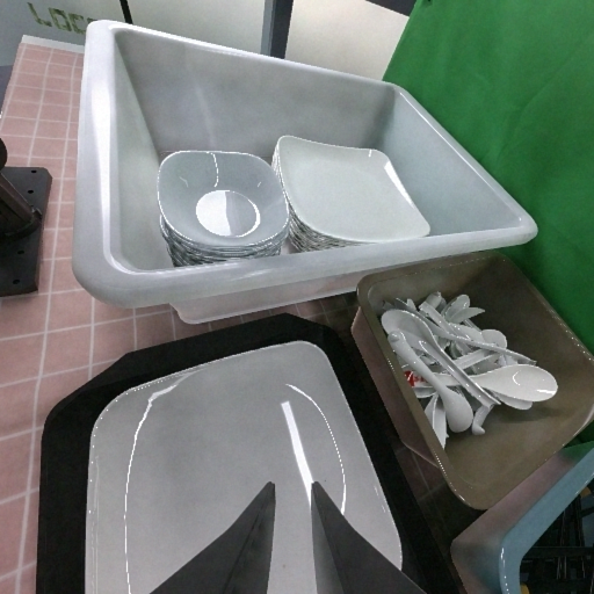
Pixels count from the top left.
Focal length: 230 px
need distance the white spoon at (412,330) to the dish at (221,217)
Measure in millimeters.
256
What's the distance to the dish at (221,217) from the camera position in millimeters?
253
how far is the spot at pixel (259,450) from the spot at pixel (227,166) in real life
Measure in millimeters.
308
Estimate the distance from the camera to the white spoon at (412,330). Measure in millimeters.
276
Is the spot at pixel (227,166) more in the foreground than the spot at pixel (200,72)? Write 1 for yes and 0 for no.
1
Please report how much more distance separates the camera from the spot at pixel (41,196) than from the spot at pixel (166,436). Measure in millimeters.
84
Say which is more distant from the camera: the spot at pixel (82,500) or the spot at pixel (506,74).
spot at pixel (506,74)
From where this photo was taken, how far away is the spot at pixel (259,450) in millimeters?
232
